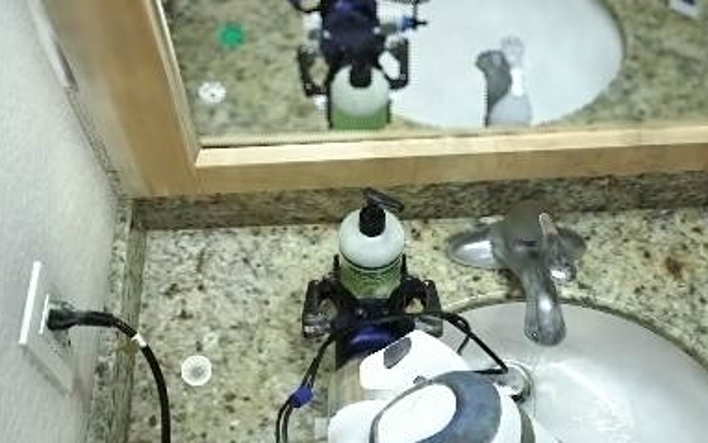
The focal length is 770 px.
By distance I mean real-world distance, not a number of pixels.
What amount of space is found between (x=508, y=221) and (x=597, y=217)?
16.0cm

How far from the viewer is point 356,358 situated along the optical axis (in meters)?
0.697

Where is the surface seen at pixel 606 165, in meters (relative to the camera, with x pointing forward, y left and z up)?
(0.853, -0.276, 0.061)

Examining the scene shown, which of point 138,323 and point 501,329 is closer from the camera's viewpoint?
point 138,323

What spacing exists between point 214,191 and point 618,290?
47.1 centimetres

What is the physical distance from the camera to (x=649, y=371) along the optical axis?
0.944 m

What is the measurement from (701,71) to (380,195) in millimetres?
331

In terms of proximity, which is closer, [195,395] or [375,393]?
[375,393]

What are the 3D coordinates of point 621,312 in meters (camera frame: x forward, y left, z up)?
(0.879, -0.300, -0.102)

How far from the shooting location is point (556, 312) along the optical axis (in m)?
0.789

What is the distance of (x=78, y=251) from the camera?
0.713 m

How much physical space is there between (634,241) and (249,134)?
0.471m

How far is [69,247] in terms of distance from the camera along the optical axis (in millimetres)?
688

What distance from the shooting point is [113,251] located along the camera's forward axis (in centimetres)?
82.2

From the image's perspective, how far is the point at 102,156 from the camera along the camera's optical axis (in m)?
0.779

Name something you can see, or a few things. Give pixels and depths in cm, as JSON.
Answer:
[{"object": "black power cord", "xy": [82, 317], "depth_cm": 61.1}, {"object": "plumbing fixture", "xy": [536, 215], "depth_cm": 81.0}]

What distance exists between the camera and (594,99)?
0.777 meters

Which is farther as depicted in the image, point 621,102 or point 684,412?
point 684,412
